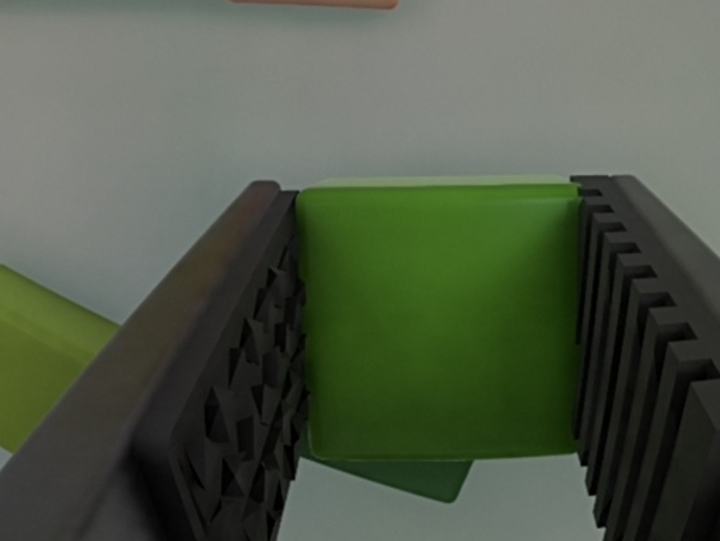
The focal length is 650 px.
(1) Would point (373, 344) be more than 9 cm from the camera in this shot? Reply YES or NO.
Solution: NO
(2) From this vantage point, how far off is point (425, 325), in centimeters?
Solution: 6.2
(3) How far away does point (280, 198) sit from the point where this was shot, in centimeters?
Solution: 6.2
